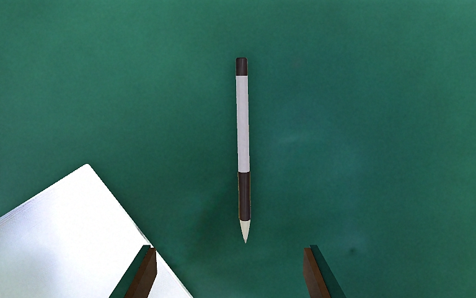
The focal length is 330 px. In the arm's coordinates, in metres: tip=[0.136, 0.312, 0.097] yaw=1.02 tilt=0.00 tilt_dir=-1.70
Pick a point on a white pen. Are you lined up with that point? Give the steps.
White pen: pixel (243, 205)
Spot straight below the gripper: (232, 197)
Offset right in the image: about 0.007 m
Offset up in the image: about -0.002 m
Image right, in the arm's axes = (cos(yaw), sin(yaw)) = (cos(1.02), sin(1.02)) = (0.523, 0.852)
Image up, in the arm's axes = (-sin(yaw), cos(yaw)) = (-0.852, 0.523)
Move = offset right * image right + offset up * image up = 0.007 * (0.523, 0.852) + (-0.002) * (-0.852, 0.523) = (0.005, 0.005) m
New position = tip + move = (0.136, 0.312) + (0.005, 0.005) = (0.141, 0.317) m
Distance to move = sqrt(0.005^2 + 0.005^2) = 0.007 m
Lined up (within 0.02 m)? 0.007 < 0.02, so yes
